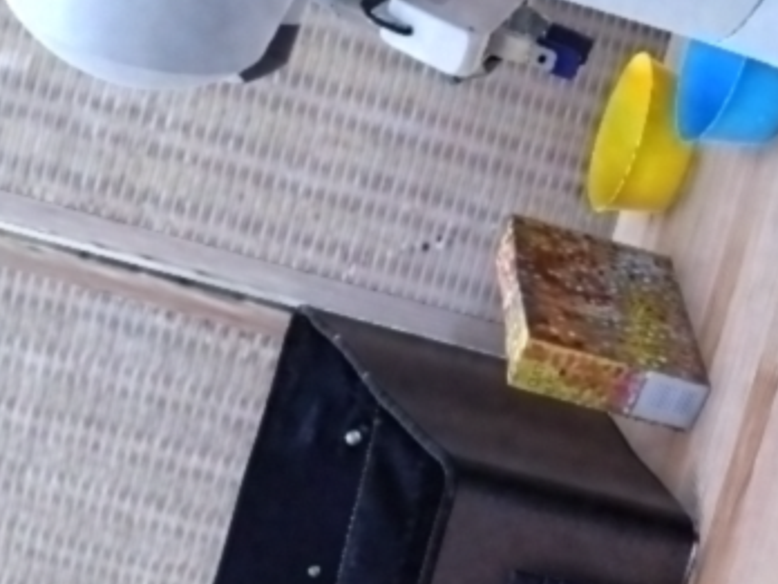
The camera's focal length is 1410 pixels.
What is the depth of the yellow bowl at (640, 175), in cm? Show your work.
True span ≈ 10.1 cm
Edges: (625, 209), (671, 69)
Span in the image = √((671 - 625)² + (209 - 69)²) = 147 px
Distance = focal length × true span / span in the image = 1410 × 10.1 / 147 = 96.9 cm
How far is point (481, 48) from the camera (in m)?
0.988
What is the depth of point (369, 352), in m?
0.972
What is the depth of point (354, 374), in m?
1.118
